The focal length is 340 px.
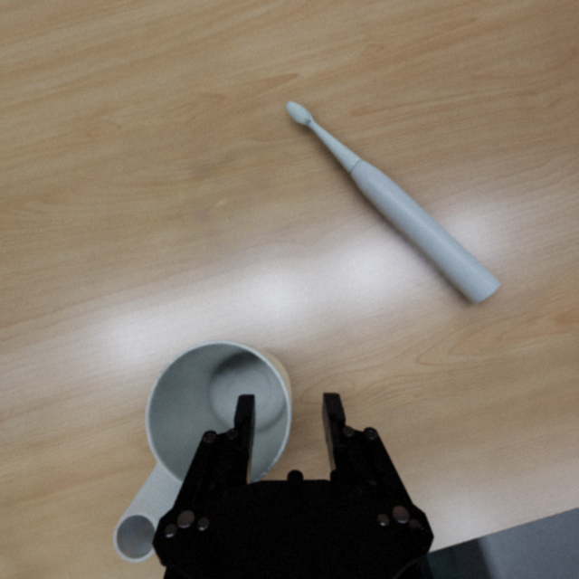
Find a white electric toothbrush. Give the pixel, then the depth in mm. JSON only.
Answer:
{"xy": [454, 254], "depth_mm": 252}

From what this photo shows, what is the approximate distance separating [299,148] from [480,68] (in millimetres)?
180

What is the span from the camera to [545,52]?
30.3 centimetres

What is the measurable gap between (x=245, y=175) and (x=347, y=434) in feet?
0.753

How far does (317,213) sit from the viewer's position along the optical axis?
0.942ft

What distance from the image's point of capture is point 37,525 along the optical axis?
0.839ft

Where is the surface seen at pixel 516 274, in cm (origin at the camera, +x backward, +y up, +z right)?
(-27.2, 1.2, 18.3)

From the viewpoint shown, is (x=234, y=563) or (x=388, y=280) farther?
(x=388, y=280)

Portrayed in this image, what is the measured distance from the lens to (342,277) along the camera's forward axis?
0.277 m

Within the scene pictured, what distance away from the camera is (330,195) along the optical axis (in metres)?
0.289

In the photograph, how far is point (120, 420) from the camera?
266 mm

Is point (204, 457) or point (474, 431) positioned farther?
point (474, 431)

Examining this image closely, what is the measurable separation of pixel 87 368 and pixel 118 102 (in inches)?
9.49

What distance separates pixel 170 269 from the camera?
28.4 cm

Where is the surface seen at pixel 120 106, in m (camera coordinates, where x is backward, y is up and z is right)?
(-0.312, 0.170, -0.156)

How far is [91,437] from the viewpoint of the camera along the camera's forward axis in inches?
10.41

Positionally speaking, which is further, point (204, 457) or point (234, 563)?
point (204, 457)

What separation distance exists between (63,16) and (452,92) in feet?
1.247
